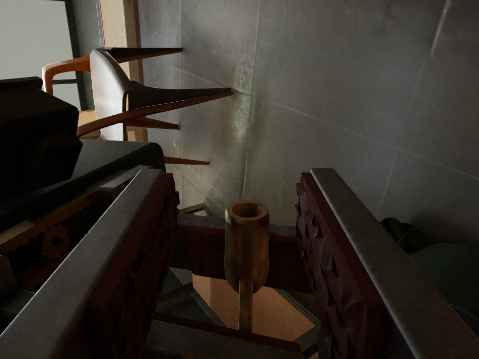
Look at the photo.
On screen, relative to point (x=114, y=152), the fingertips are lower.
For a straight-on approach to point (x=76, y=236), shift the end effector 2.1in to the left and 1.0in down.
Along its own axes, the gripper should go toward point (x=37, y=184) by 2.0in to the left and 0.1in up.
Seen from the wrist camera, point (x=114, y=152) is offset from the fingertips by 2.1in to the left.
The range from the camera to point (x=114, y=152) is 5.6in.
